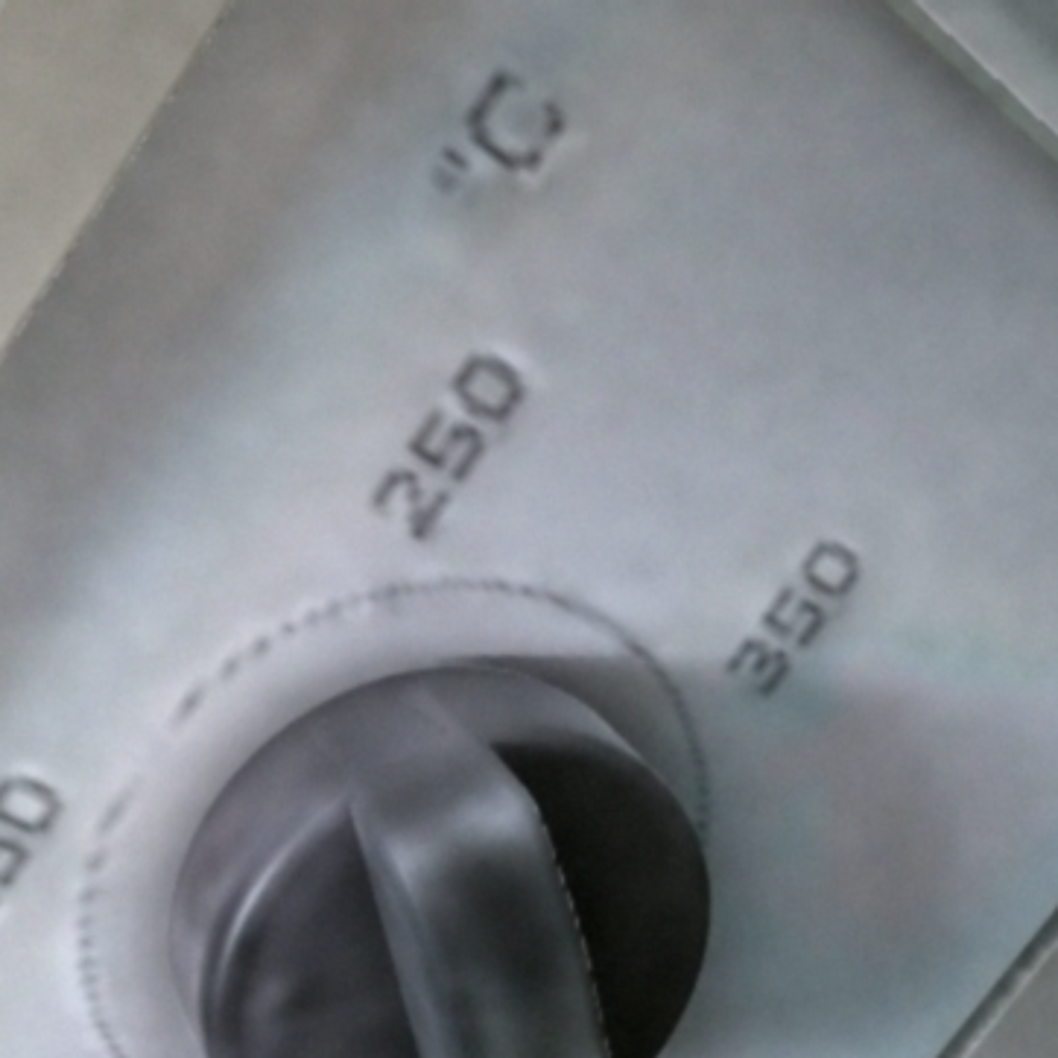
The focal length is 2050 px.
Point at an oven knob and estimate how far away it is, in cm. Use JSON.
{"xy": [486, 843], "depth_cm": 13.4}
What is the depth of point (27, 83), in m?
0.115
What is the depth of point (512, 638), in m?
0.155
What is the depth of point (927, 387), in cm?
15.7
